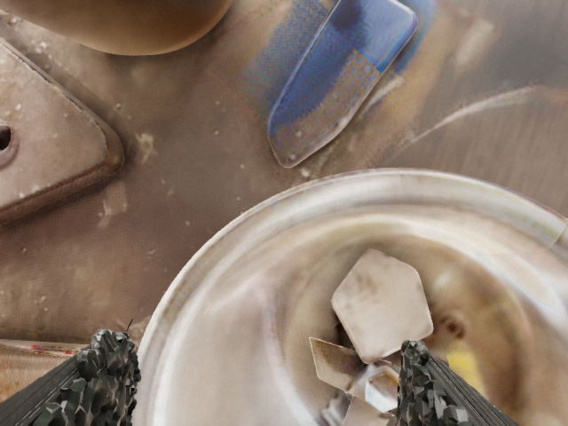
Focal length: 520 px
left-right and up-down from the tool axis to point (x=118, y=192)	left: 3.0 inches, then down: 1.3 inches
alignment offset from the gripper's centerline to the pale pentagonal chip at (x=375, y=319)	right: 1.3 inches, then down: 1.7 inches
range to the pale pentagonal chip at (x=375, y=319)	6.9 inches
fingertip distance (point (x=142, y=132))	6.8 inches
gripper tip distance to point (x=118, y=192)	6.7 inches
